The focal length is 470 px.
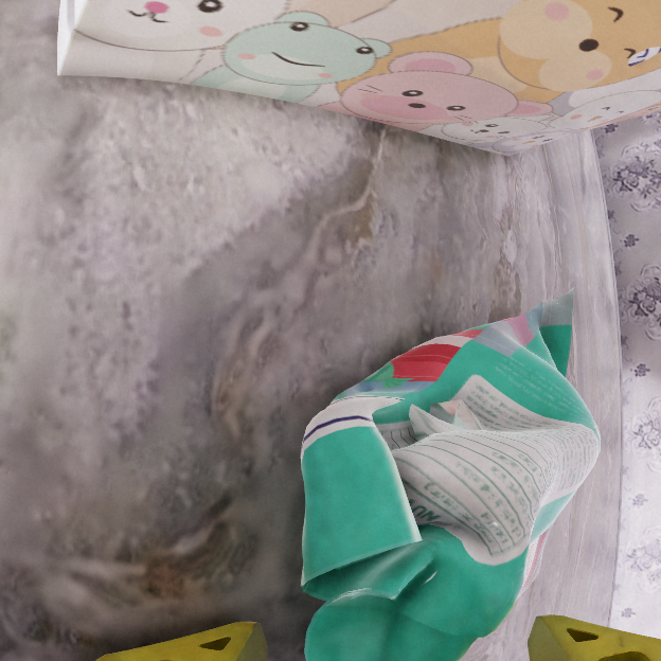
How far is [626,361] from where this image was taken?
346 mm

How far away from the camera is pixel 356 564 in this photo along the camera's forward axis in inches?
3.10

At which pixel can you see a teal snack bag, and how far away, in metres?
(410,557), 0.068 metres

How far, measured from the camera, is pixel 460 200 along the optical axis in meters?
0.179

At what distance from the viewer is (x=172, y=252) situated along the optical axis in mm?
99

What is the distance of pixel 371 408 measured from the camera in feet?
0.284

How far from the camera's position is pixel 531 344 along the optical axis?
15.2 centimetres

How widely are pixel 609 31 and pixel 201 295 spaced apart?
11.0cm

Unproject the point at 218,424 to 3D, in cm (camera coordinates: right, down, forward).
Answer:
(-2.6, 2.1, 10.3)

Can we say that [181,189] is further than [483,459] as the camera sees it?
Yes

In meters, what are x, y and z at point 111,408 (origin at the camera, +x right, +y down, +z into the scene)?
(-0.045, 0.016, 0.087)

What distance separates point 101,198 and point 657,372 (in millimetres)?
405

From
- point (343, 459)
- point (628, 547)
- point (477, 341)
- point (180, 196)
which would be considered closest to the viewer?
point (343, 459)

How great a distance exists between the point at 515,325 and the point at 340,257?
6.6 centimetres

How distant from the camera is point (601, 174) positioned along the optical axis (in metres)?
0.366

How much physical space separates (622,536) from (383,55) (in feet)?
1.392

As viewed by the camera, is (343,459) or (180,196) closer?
(343,459)

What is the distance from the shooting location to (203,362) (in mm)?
102
